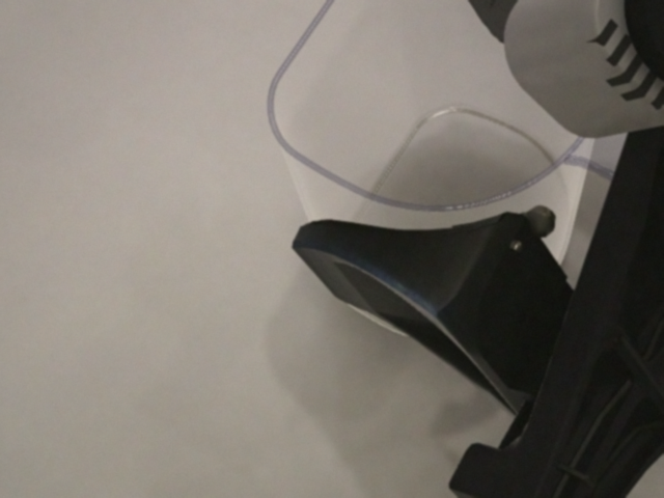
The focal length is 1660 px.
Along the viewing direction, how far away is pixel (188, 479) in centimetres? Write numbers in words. thirty-nine centimetres
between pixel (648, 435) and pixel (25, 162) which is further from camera pixel (25, 162)
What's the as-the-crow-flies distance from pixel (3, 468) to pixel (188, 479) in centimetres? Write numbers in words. five centimetres
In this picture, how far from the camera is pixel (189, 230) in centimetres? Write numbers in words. forty-two centimetres
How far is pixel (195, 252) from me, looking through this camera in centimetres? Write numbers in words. forty-two centimetres
